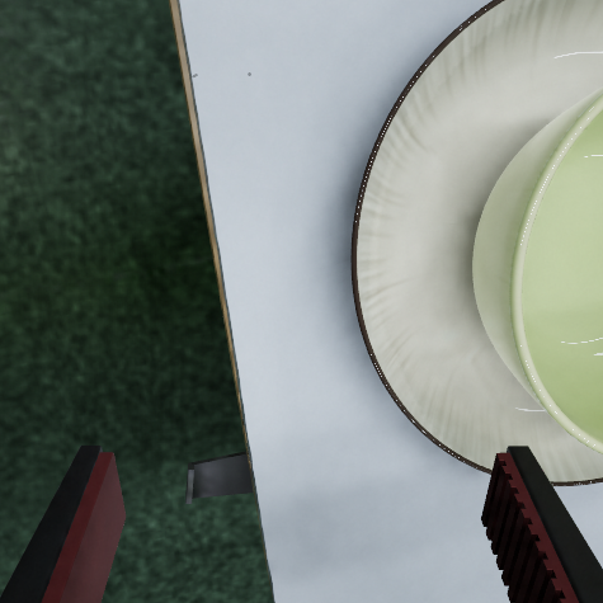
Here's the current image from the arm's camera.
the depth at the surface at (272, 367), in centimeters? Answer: I'd say 23.5 centimeters.
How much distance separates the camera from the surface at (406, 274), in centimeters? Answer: Maybe 22.7 centimeters.
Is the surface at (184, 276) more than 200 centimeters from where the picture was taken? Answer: No
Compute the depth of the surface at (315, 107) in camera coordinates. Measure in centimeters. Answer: Close to 22.1 centimeters.
